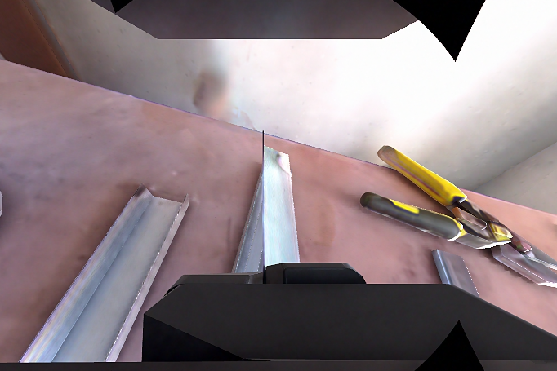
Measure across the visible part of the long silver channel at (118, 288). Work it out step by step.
Real size ≈ 5.2 cm
Endpoints: (84, 265), (141, 304)
Apparent size = √((141 − 84)² + (304 − 265)²) = 69 px
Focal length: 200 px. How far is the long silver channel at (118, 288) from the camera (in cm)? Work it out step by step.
Distance = focal length × real size / apparent size = 200 × 5.2 / 69 = 15.1 cm
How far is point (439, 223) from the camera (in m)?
0.233
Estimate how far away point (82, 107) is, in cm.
28.2
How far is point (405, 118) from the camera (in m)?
0.887
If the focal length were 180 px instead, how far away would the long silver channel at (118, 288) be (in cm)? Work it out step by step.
Distance = focal length × real size / apparent size = 180 × 5.2 / 69 = 13.6 cm
